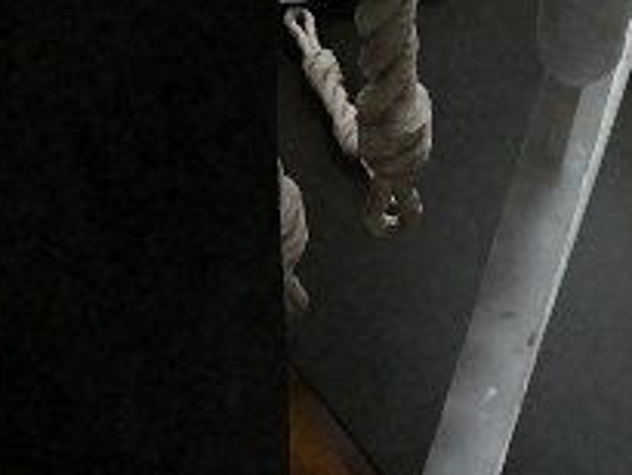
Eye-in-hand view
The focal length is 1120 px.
Of the point at (556, 421) and the point at (522, 94), the camera is farther from the point at (522, 94).
Of the point at (325, 109) and the point at (211, 158), the camera is farther from the point at (325, 109).
Of the point at (294, 208) and the point at (161, 362), the camera is farther from the point at (294, 208).
Looking through the camera, the point at (257, 380) is about 8.3 centimetres away.
